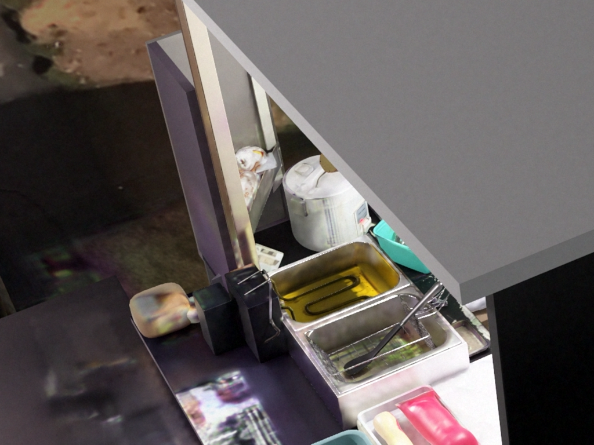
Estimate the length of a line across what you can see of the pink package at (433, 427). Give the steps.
Real size ~ 8.4 cm
Endpoints: (423, 437), (449, 413)
Size in pixels = sqrt((449 - 423)**2 + (437 - 413)**2) = 35 px
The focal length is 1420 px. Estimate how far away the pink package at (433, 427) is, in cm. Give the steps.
Depth = focal length * real size / size in pixels = 1420 * 8.4 / 35 = 340.8 cm
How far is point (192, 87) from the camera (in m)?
3.590
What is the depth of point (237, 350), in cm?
381.4
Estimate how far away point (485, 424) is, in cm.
338.7
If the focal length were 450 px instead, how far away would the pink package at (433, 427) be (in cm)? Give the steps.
Depth = focal length * real size / size in pixels = 450 * 8.4 / 35 = 108.0 cm
